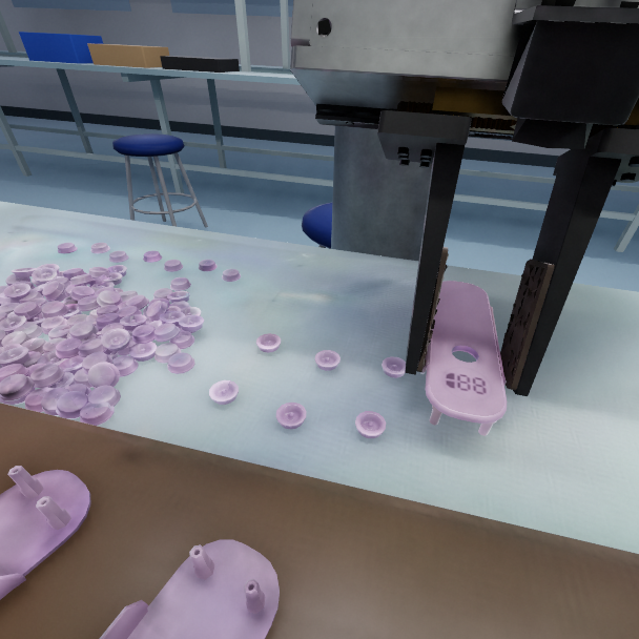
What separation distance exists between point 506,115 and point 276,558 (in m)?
0.14

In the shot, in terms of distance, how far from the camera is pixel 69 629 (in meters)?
0.08

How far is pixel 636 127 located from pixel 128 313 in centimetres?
20.3

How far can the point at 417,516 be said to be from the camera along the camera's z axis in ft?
0.33

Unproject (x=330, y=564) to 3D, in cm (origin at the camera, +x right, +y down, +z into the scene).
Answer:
(0.3, 6.5, 9.0)

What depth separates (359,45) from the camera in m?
0.11

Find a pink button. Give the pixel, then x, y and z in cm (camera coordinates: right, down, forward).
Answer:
(53, 362), at (-11.4, 1.9, 16.0)

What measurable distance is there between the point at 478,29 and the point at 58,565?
179 mm

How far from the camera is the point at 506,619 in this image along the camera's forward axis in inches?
3.13

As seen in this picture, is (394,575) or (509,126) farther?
(509,126)

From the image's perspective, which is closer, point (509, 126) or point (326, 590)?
point (326, 590)

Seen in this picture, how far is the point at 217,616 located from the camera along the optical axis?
7.9 cm

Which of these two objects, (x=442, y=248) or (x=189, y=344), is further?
(x=189, y=344)

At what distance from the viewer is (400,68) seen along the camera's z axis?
10.8 cm

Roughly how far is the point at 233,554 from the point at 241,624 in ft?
0.05

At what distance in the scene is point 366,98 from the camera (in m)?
0.13

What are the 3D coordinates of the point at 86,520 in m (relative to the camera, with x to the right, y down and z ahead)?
(-0.065, 0.057, 0.100)

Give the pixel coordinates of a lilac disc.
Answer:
(107,378)

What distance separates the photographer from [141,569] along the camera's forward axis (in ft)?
0.29

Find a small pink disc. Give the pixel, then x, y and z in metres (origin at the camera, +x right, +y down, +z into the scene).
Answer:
(369, 424), at (0.019, 0.040, 0.132)
